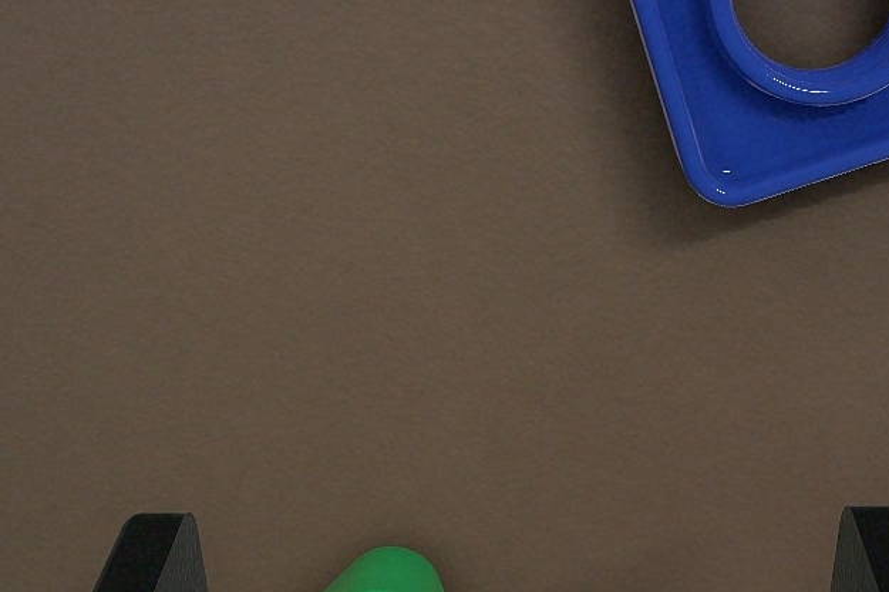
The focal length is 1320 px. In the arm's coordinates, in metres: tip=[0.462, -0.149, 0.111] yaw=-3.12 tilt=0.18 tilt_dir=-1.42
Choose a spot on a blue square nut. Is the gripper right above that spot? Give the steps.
Blue square nut: pixel (727, 114)
Going straight down, the gripper lands at: (533, 401)
Offset right in the image ≈ 0.024 m
Offset up in the image ≈ 0.041 m
Image right, in the arm's axes = (cos(yaw), sin(yaw)) = (cos(-3.12), sin(-3.12)) = (-1.000, -0.022)
Image up, in the arm's axes = (-sin(yaw), cos(yaw)) = (0.022, -1.000)
Move = offset right × image right + offset up × image up = 0.024 × (-1.000, -0.022) + 0.041 × (0.022, -1.000) = (-0.023, -0.042) m
New position = tip + move = (0.462, -0.149) + (-0.023, -0.042) = (0.439, -0.191) m
Distance to move = √((-0.023)² + (-0.042)²) = 0.048 m
Lined up (within 0.02 m)? 0.048 ≥ 0.02, so no
